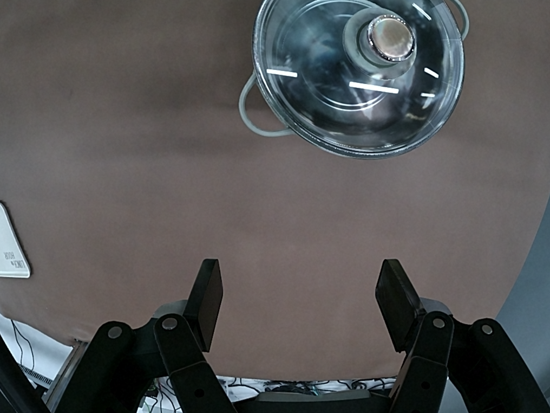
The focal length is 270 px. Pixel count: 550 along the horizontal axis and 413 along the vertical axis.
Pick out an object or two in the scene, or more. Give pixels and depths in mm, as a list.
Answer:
- clear glass pot lid (338, 39): 213 mm

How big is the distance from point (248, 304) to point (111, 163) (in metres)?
0.375

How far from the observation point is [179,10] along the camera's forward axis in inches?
13.02

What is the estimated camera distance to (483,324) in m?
0.068

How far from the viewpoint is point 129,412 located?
63 millimetres

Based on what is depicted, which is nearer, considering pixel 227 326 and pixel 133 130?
pixel 133 130

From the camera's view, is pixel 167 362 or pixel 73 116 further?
pixel 73 116

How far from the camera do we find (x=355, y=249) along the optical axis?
47.4cm

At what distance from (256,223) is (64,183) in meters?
0.400

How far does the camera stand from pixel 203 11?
333 mm

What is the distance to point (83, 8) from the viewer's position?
1.032ft

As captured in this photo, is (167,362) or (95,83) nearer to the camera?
(167,362)

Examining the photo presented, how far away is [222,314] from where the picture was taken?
21.14 inches

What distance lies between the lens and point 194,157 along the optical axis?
1.374 ft

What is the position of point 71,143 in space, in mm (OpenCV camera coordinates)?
(-383, -122, 407)

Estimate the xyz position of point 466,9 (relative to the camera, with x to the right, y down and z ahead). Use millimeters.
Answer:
(324, -350, 303)

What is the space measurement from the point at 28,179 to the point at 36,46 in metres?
0.282

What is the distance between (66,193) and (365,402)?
59.5 cm
